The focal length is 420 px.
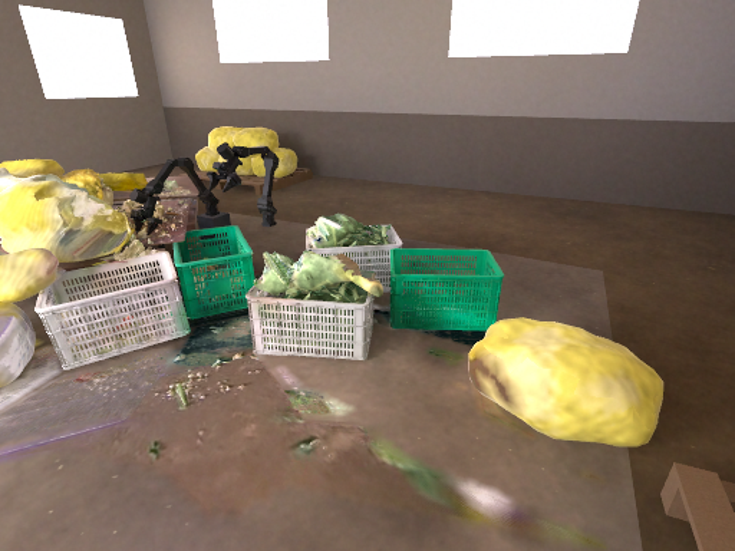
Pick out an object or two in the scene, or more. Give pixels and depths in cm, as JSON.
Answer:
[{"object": "green crate", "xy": [485, 279], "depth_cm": 193.5}, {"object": "white crate", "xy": [56, 326], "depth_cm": 166.4}, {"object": "green plastic basket", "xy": [218, 289], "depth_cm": 206.5}]

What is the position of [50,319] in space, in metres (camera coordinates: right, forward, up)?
(-1.247, 1.644, -0.172)

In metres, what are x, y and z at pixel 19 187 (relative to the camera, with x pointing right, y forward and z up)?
(-1.550, 1.858, 0.393)

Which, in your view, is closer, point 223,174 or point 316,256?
point 316,256

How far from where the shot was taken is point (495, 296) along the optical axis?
1.97m

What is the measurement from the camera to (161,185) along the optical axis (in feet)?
7.38

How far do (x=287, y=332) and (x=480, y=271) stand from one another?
109.4 centimetres

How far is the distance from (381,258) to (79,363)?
147.6 centimetres

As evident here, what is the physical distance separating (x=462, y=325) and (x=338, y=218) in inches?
35.22

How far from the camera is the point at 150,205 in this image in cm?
221.7

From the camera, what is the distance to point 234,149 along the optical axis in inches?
81.91

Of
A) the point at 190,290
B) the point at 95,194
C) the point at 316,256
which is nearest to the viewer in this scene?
the point at 316,256

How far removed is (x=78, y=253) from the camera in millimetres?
1922

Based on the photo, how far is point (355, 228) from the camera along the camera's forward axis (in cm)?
230.7

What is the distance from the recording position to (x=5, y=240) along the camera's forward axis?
190.3cm

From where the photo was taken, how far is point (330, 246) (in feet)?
7.42

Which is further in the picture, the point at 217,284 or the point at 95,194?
the point at 95,194

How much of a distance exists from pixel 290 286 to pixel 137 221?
110.4 centimetres
